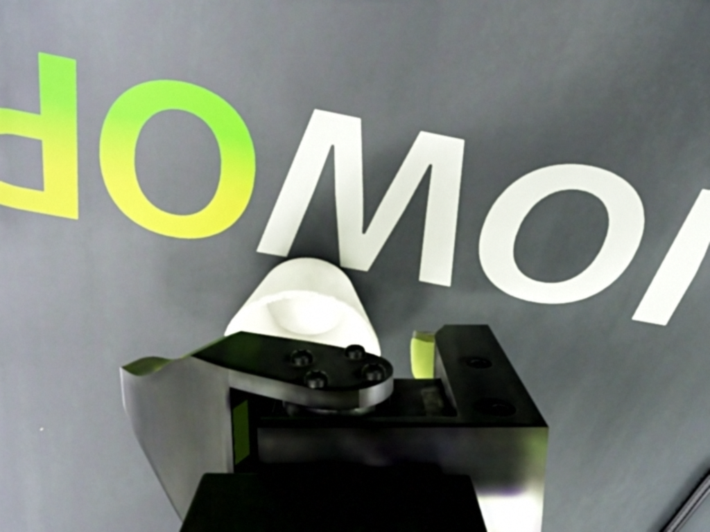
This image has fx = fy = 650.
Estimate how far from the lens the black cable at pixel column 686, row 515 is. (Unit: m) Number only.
0.214
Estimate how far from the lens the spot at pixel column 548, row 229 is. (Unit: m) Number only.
0.163
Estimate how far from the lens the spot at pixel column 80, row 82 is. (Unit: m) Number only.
0.143
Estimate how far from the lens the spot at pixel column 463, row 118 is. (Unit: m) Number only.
0.147
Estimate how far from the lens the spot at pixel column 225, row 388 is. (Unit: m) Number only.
0.097
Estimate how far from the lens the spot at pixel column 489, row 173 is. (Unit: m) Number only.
0.155
